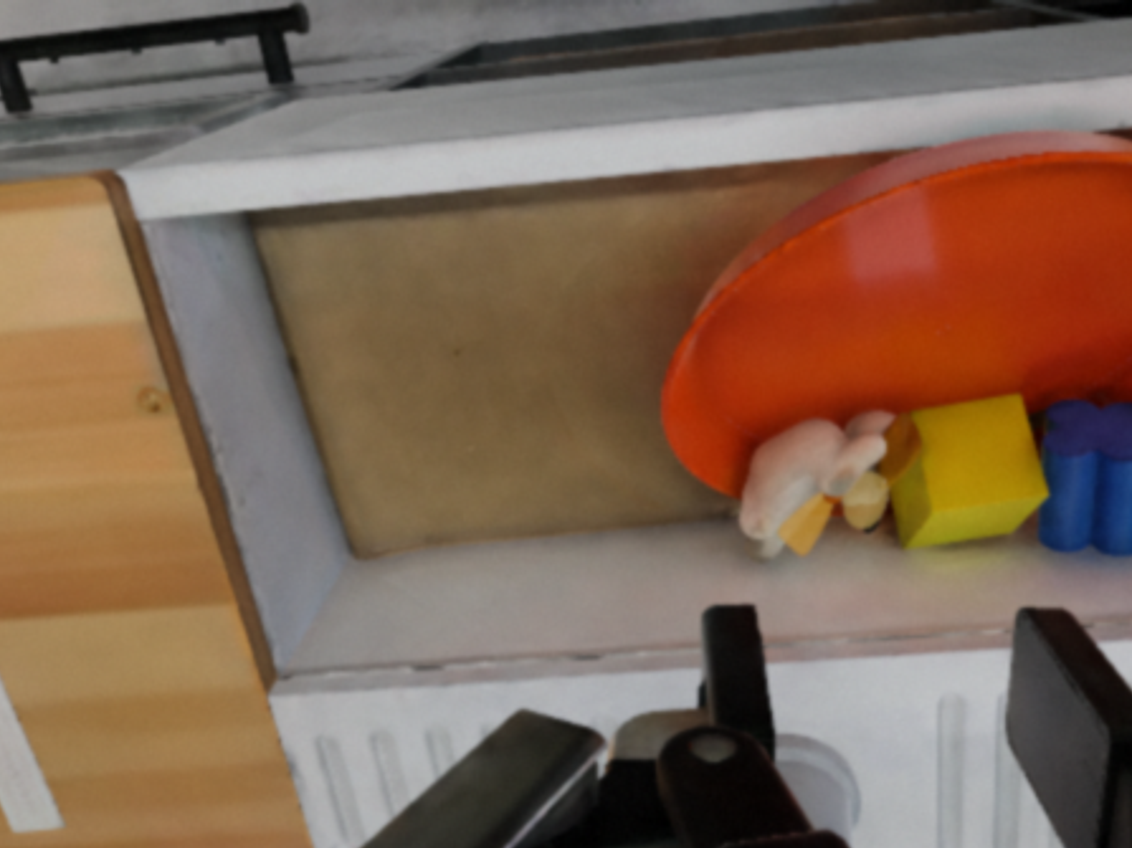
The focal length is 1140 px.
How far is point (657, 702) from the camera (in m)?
0.363
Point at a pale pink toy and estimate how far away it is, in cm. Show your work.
Position in the image: (829, 474)
Opposite edges: (742, 499), (911, 467)
Span in pixels = sqrt((911 - 742)^2 + (499 - 467)^2) = 172 px
Physical span ≈ 5.8 cm
Depth = focal length * physical span / span in pixels = 1140 * 5.8 / 172 = 38.4 cm
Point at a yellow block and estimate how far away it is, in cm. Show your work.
Position in the image: (971, 459)
Opposite edges: (954, 405), (976, 538)
Span in pixels = sqrt((976 - 954)^2 + (538 - 405)^2) = 135 px
Physical span ≈ 4.8 cm
Depth = focal length * physical span / span in pixels = 1140 * 4.8 / 135 = 40.5 cm
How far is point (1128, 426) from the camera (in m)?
0.383
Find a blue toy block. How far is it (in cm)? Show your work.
Position in the image: (1095, 492)
Opposite edges: (1094, 549), (1100, 410)
Span in pixels = sqrt((1100 - 1094)^2 + (549 - 410)^2) = 139 px
Physical span ≈ 4.8 cm
Depth = focal length * physical span / span in pixels = 1140 * 4.8 / 139 = 39.4 cm
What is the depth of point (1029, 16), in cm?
60.3
